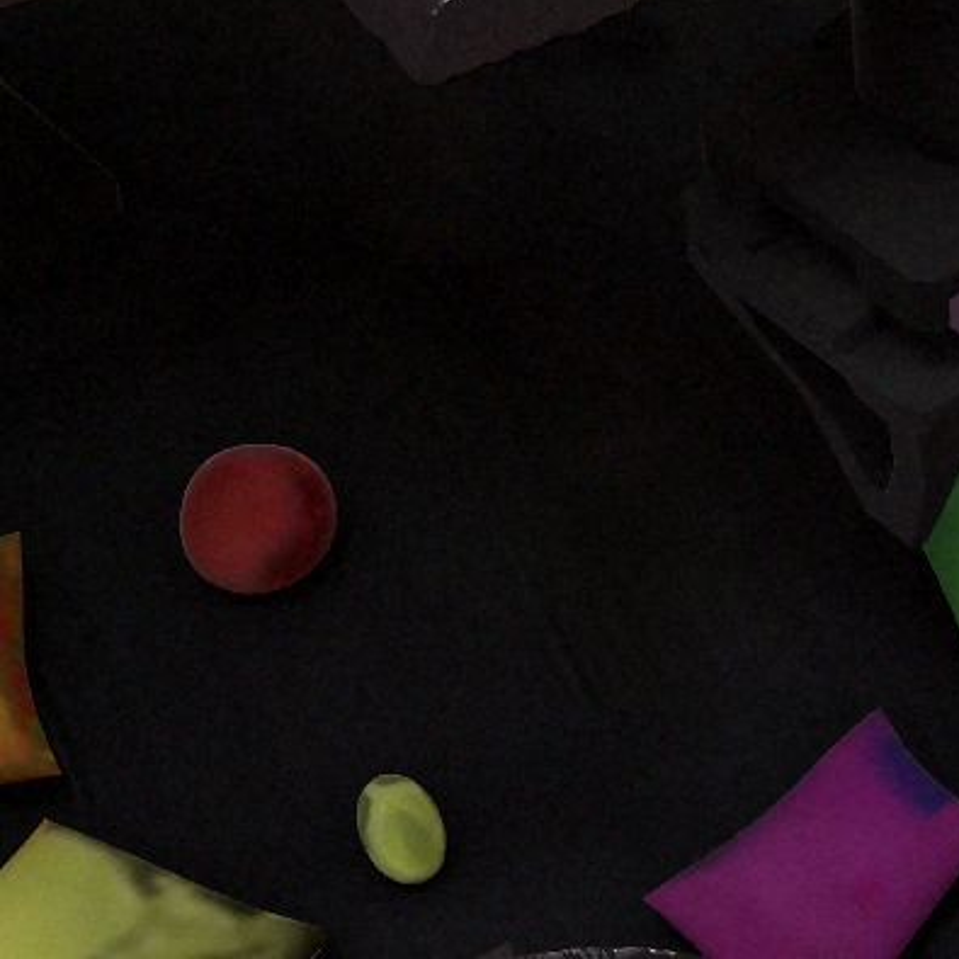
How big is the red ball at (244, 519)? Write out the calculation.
Physical size ≈ 3.3 cm
Opposite edges: (179, 519), (337, 519)
Size in pixels = 337 - 179 = 158 px
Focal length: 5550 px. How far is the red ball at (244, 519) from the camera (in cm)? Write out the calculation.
Distance = focal length · physical size / size in pixels = 5550 · 3.3 / 158 = 115.9 cm
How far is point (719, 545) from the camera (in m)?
1.181
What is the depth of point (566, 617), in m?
1.169
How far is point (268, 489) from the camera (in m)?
1.160
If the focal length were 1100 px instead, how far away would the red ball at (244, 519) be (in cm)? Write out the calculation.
Distance = focal length · physical size / size in pixels = 1100 · 3.3 / 158 = 23.0 cm
